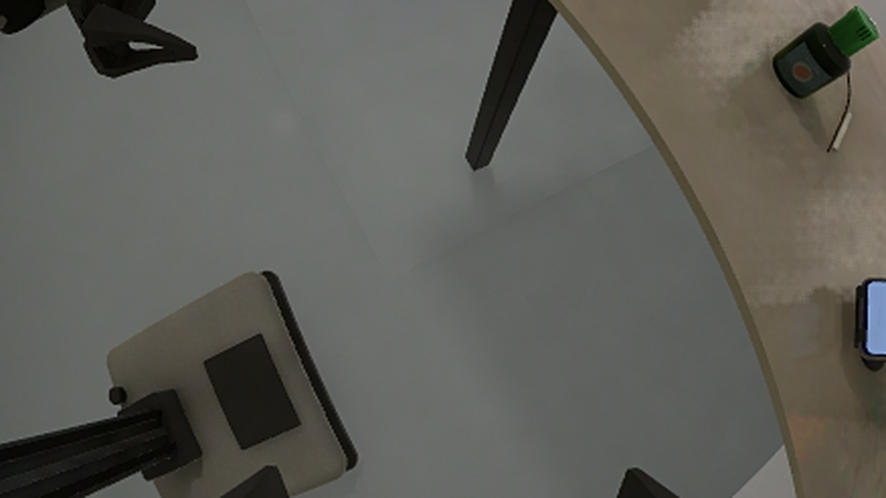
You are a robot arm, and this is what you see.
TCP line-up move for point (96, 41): 21.6 cm left; 16.7 cm up.
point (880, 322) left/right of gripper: Right.
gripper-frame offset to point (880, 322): 40.8 cm right; 3.8 cm down; 15.9 cm forward.
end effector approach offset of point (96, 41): 13.2 cm.
